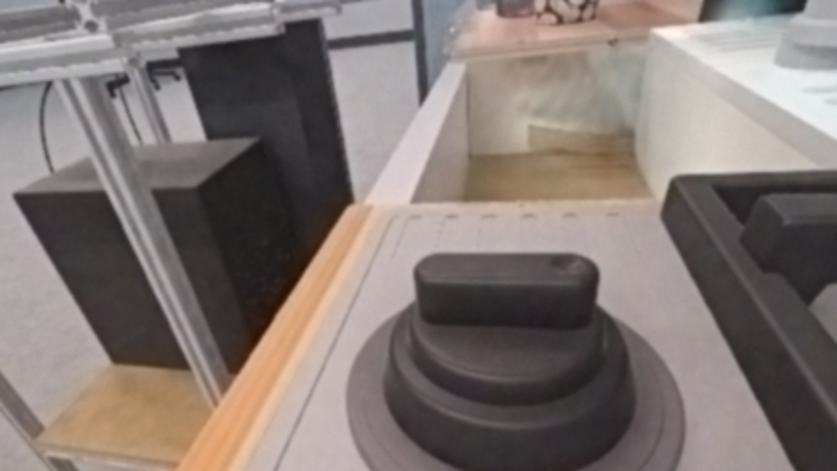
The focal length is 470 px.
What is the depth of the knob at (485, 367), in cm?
6.1
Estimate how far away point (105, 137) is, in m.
0.300
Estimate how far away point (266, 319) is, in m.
0.598
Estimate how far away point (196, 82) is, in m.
0.581
